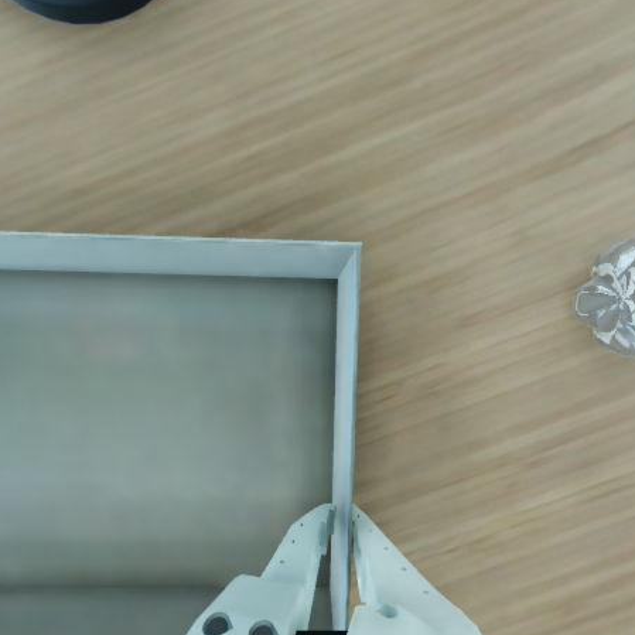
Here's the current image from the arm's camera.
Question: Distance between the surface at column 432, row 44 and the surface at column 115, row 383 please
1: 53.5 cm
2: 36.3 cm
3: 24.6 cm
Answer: 3

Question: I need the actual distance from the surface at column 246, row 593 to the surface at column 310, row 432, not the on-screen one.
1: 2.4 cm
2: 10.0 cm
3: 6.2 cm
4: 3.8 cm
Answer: 2

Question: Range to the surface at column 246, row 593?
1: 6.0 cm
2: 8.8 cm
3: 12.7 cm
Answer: 1

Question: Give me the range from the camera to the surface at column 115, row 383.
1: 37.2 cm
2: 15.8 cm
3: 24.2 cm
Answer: 2

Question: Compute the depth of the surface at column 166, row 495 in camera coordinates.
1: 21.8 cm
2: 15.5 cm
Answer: 2

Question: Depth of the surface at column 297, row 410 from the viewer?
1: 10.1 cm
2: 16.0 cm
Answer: 2

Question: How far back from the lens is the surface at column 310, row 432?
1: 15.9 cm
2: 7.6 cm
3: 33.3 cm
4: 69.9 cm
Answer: 1

